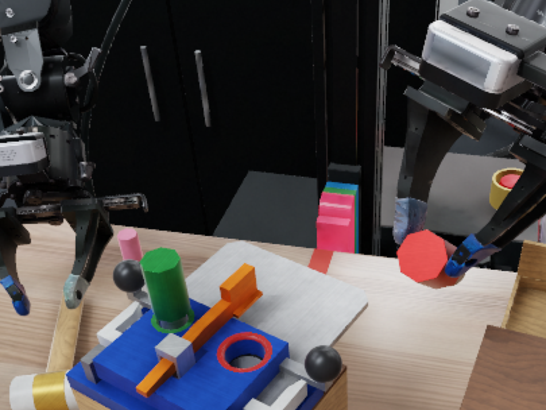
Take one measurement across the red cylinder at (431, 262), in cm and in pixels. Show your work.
Actual size ≈ 2.7 cm
Opposite edges: (419, 283), (445, 240)
Apparent size = √((445 − 419)² + (283 − 240)²) = 50 px
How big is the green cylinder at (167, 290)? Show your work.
Actual size ≈ 5.3 cm
Opposite edges: (156, 248), (177, 328)
Apparent size = √((177 − 156)² + (328 − 248)²) = 83 px
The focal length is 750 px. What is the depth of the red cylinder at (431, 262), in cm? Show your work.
Distance = focal length × actual size / apparent size = 750 × 2.7 / 50 = 40.5 cm
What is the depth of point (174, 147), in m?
1.452
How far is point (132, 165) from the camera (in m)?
1.505
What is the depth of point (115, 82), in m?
1.382
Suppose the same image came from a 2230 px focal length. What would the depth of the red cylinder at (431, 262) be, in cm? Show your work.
Distance = focal length × actual size / apparent size = 2230 × 2.7 / 50 = 120.4 cm
